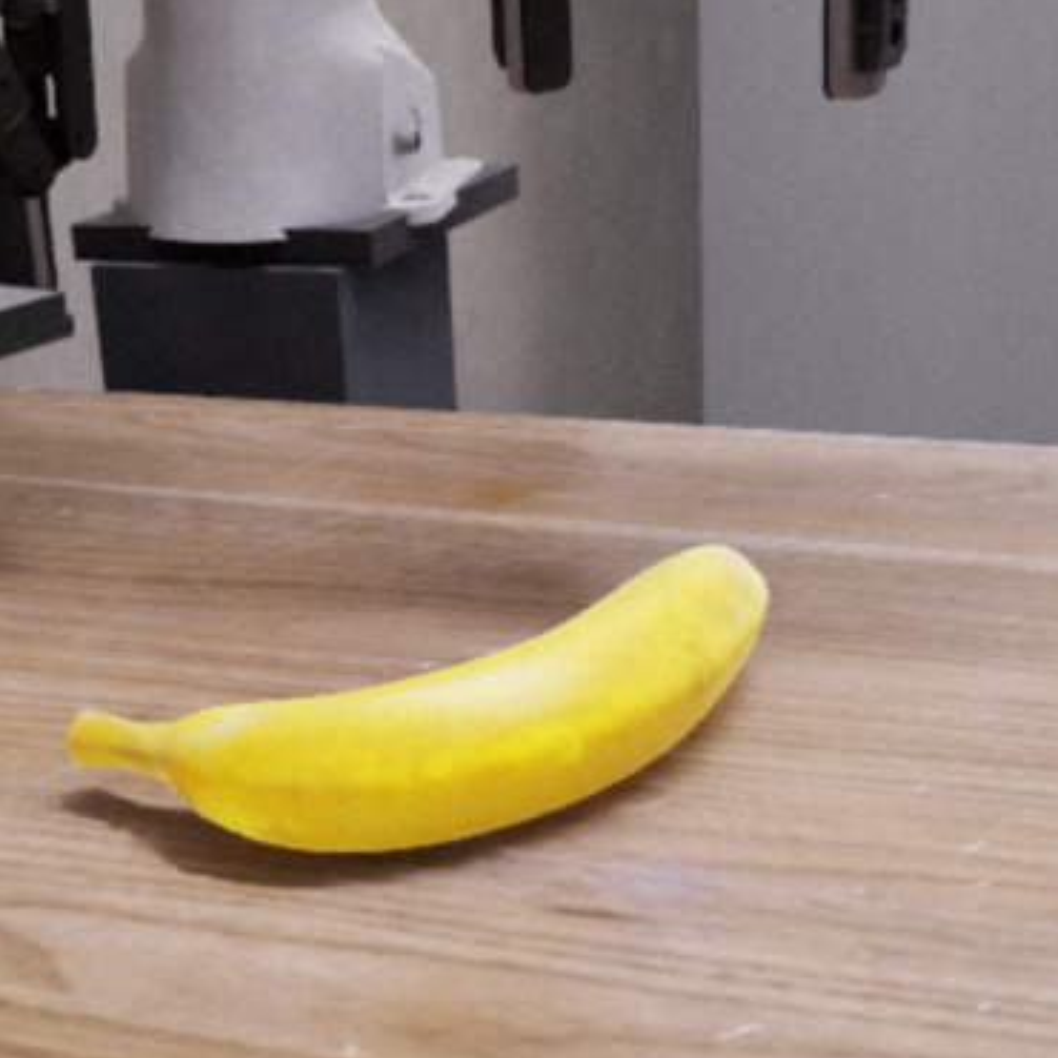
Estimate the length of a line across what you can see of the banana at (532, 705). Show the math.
Actual size ≈ 13.2 cm
Endpoints: (183, 798), (751, 647)
Apparent size = sqrt((751 - 183)^2 + (798 - 647)^2) = 588 px
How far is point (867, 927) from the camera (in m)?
0.383
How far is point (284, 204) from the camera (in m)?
1.015
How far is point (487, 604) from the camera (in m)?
0.554
